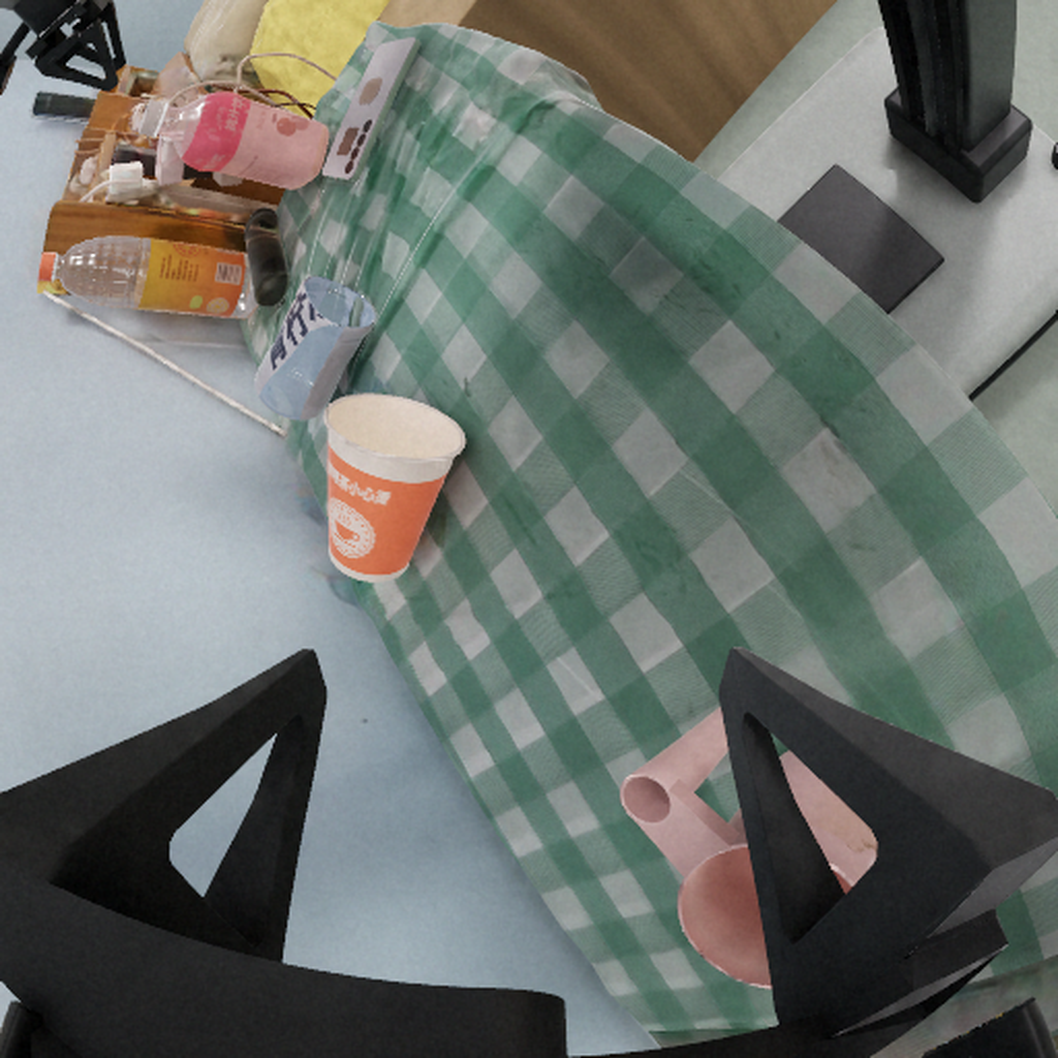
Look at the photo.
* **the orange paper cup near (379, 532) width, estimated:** 3 inches
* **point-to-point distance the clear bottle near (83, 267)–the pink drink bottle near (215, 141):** 8 inches
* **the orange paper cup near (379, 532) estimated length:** 5 inches
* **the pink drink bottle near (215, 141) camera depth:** 15 inches
